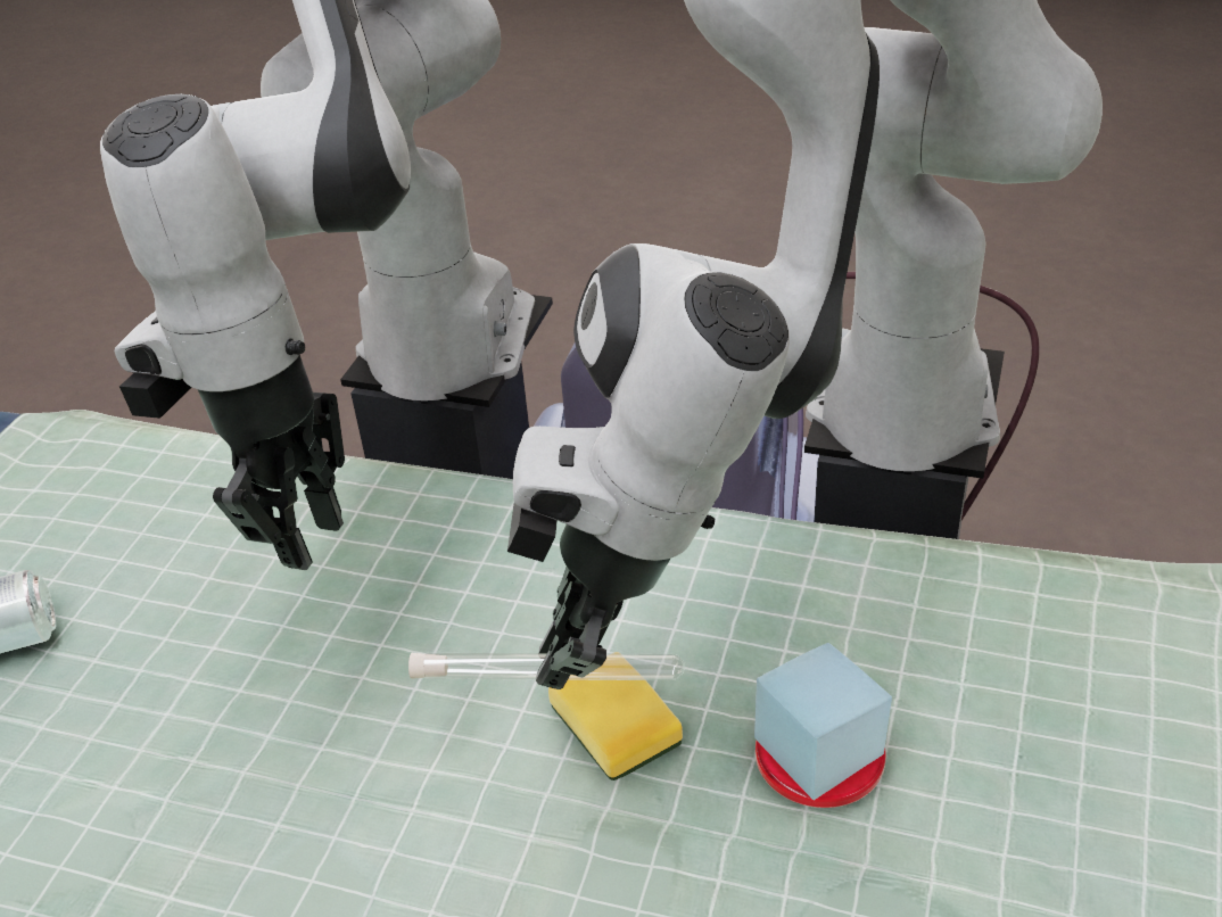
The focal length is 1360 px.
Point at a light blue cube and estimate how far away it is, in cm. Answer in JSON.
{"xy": [816, 728], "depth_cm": 96.2}
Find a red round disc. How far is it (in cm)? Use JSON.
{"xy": [770, 775], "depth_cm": 101.9}
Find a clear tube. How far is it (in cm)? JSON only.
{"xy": [456, 661], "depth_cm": 102.8}
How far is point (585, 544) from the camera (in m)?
0.91
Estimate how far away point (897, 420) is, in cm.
126.6
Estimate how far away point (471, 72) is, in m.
1.27
